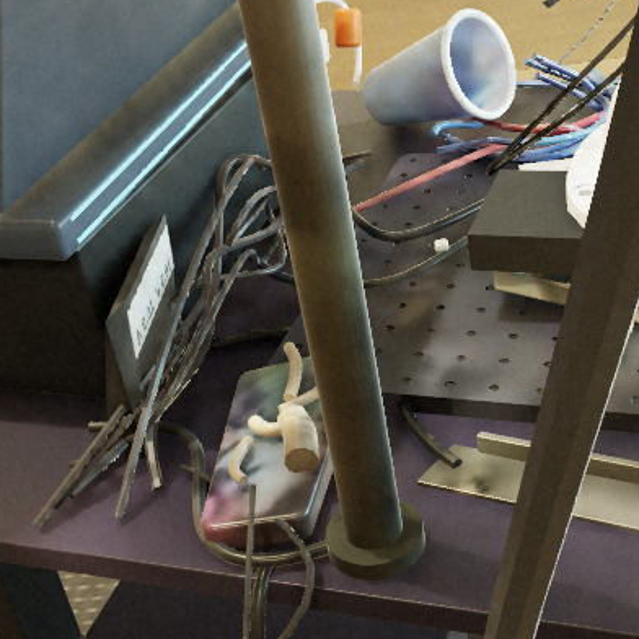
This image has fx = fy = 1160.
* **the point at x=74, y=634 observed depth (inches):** 47.7
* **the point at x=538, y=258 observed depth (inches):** 26.2
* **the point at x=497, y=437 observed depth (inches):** 23.8
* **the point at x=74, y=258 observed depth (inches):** 25.8
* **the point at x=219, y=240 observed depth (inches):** 28.9
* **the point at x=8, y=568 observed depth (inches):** 43.3
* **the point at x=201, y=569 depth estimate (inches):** 22.7
